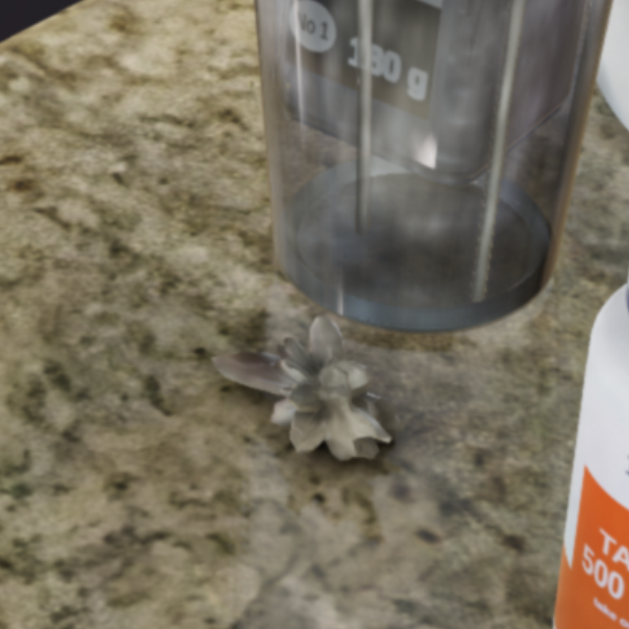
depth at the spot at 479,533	47.4 centimetres
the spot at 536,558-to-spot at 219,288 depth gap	7.1 centimetres
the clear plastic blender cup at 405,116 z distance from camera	48.1 centimetres
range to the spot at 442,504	48.1 centimetres
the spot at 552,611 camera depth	45.7 centimetres
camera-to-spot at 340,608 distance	45.6 centimetres
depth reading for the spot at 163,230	55.9 centimetres
